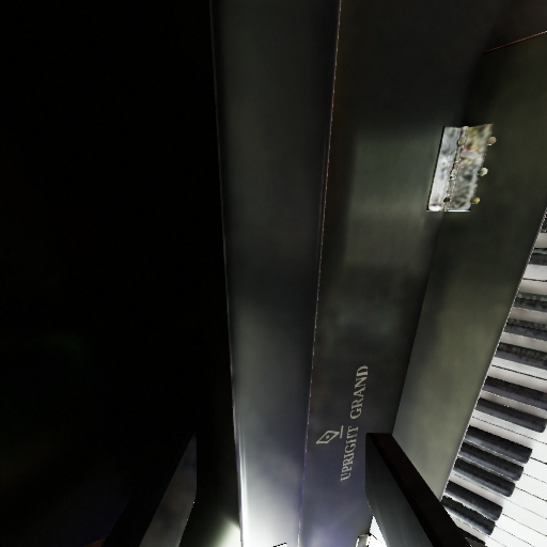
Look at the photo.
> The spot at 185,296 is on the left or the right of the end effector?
left
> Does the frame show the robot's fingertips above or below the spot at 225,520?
above
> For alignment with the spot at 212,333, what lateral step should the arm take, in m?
left: 0.041
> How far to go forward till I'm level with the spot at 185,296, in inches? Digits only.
1.6
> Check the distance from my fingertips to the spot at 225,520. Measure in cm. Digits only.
19.5
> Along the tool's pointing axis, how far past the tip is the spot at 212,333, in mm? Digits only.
63
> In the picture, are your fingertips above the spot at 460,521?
yes
